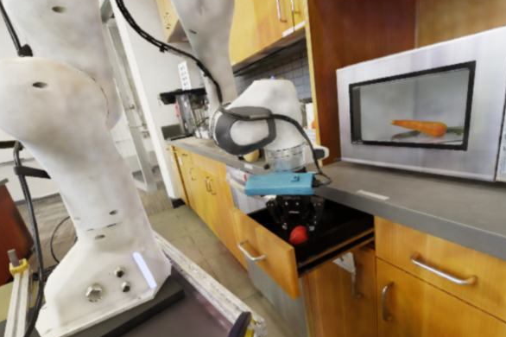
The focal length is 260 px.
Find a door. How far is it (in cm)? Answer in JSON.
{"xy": [202, 214], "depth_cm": 248.5}
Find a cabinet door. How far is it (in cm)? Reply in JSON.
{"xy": [351, 333], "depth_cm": 80.6}
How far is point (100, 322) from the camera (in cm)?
41.4
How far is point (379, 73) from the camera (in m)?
0.62
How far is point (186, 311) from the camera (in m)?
0.44
